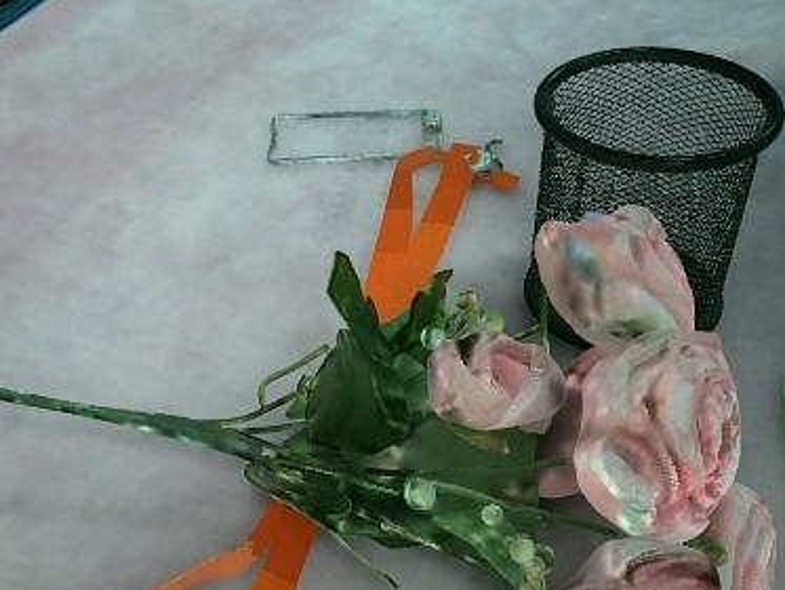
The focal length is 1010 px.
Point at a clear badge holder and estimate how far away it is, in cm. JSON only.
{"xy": [373, 127], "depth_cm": 57.1}
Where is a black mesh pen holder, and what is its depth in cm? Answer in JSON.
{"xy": [554, 79], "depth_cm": 40.2}
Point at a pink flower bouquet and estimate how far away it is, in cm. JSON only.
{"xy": [638, 390], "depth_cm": 27.3}
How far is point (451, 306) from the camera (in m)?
0.454
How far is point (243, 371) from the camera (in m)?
0.433
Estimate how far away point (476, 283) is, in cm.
46.4
